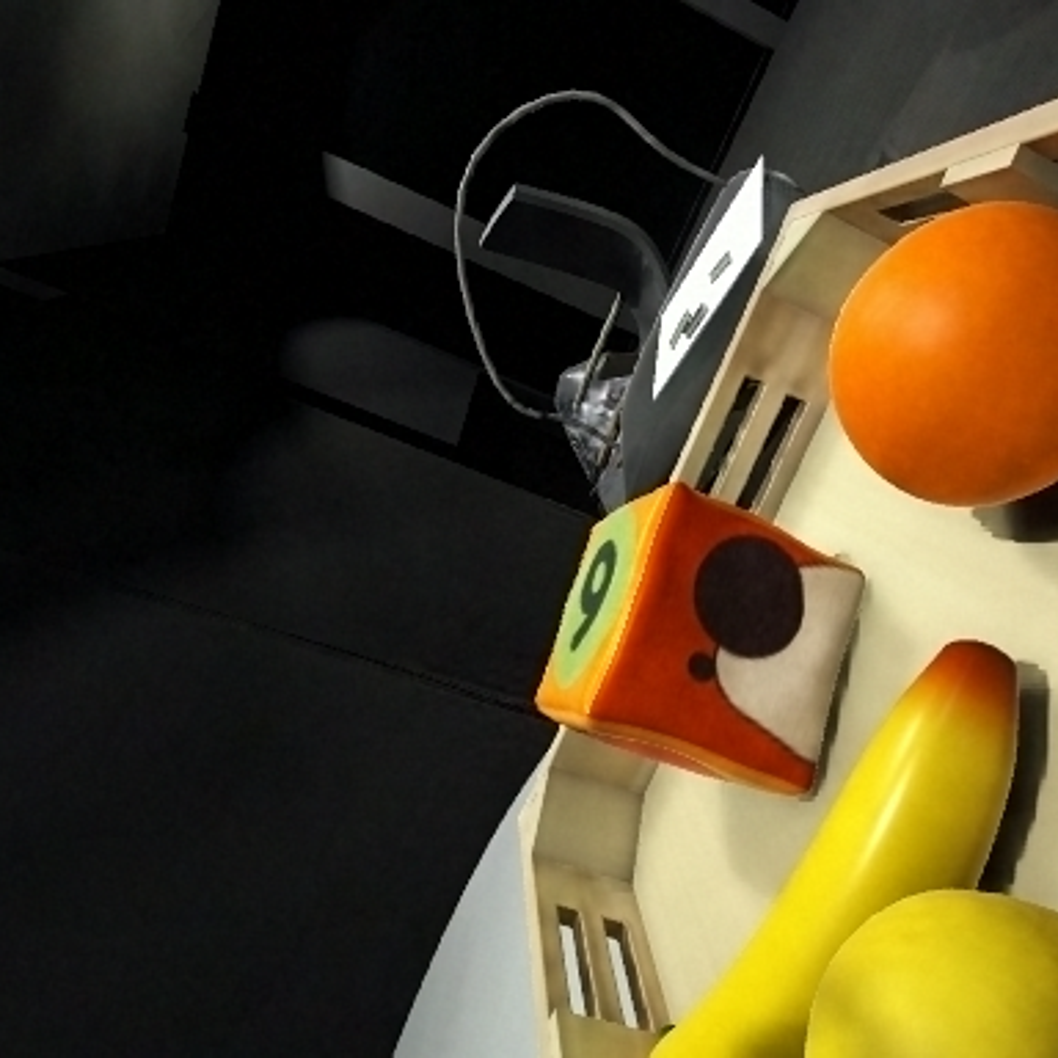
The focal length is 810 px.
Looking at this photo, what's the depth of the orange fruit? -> approx. 0.171 metres
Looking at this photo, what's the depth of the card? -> approx. 1.132 metres
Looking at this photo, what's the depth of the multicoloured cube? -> approx. 0.244 metres
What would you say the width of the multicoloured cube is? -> approx. 0.095 metres
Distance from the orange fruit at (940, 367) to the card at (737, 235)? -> approx. 1.040 metres
